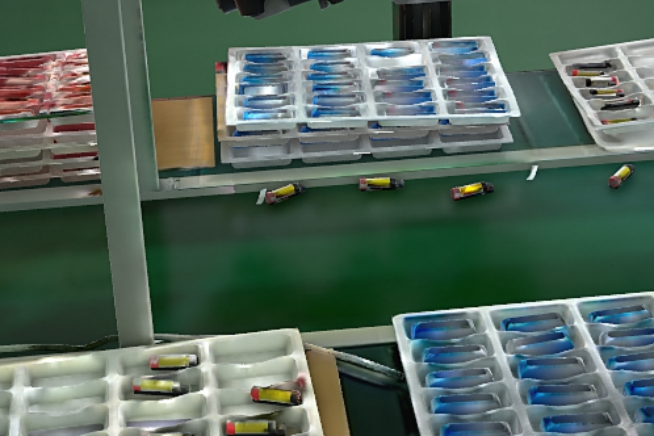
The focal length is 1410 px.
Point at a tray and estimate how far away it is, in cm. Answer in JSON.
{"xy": [146, 384], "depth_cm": 166.9}
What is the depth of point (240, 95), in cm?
229.9
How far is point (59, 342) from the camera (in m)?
1.835
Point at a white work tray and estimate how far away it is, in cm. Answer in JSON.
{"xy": [301, 68], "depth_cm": 240.2}
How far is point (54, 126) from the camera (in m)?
2.189
